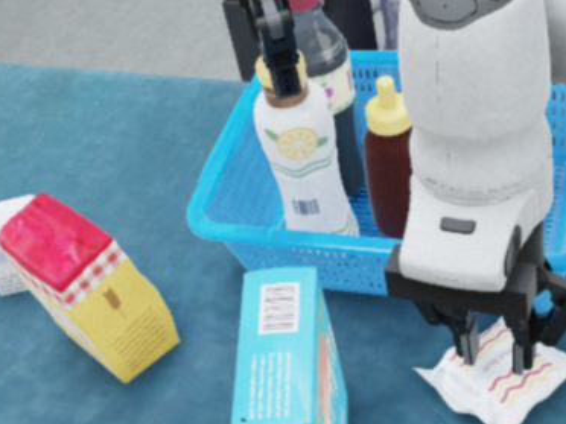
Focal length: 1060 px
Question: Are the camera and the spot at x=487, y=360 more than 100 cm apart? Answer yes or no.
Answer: no

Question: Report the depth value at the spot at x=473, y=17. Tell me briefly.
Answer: 58.7 cm or so.

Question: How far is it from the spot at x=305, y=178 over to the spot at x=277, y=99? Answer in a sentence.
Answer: That's roughly 8.2 cm.

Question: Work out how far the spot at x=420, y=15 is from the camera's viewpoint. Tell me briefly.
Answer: 60.2 cm from the camera.

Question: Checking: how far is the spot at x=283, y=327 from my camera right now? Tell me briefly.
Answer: 75.4 cm, roughly.

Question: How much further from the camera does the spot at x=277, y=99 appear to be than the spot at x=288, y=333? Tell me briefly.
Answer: 12.9 cm, approximately.

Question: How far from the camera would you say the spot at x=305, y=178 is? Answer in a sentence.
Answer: I'd estimate 92.5 cm.

